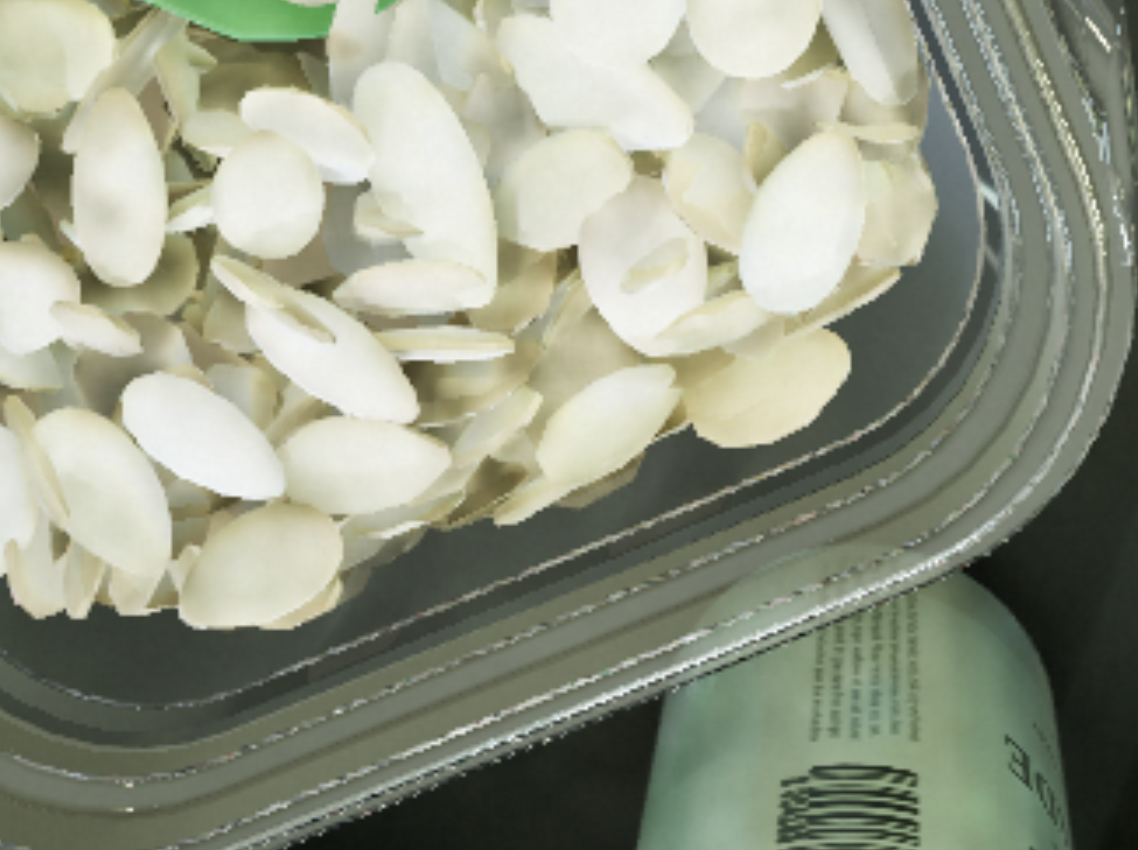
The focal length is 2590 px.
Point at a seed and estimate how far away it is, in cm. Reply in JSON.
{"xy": [124, 512], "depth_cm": 25.8}
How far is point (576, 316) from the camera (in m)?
0.26
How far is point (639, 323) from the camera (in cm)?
25.1
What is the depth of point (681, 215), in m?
0.25
